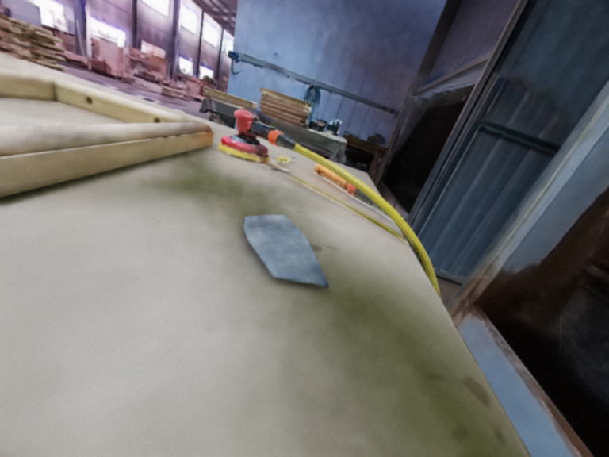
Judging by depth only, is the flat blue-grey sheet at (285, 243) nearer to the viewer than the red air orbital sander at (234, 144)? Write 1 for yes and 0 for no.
1

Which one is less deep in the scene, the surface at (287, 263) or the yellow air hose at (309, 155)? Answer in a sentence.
It looks like the surface at (287, 263) is nearer.

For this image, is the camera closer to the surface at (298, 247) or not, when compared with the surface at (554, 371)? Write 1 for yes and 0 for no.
1

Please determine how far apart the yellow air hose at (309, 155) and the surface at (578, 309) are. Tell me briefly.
Somewhere around 127.0 centimetres.

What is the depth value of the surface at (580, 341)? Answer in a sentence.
That's 95.2 centimetres.

